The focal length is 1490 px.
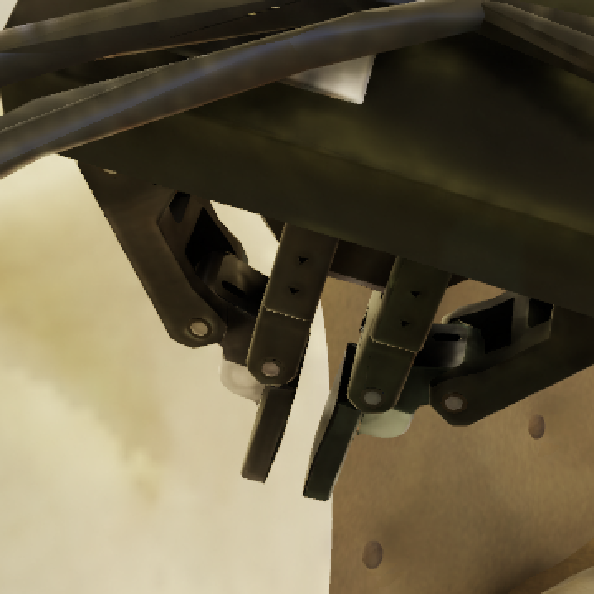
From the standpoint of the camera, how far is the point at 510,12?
0.190m

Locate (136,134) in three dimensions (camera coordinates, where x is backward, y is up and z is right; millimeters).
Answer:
(-198, 21, -21)

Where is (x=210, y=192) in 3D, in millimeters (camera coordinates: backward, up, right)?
(-206, 14, -12)

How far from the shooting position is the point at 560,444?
93.6 centimetres

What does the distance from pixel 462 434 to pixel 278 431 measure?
0.516 m

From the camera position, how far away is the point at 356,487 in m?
0.814

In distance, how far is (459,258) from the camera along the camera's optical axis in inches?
8.03

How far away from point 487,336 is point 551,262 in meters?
0.159

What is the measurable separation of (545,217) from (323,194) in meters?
0.030

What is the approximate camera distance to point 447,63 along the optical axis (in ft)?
0.648

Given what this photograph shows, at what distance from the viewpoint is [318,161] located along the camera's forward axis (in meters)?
0.192

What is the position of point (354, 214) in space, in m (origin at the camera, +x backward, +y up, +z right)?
(-0.201, 0.011, 0.008)

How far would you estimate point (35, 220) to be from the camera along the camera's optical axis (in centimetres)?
37.0

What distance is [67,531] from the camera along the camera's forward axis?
0.368m

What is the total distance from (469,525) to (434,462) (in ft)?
0.157

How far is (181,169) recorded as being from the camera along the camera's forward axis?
0.203 metres
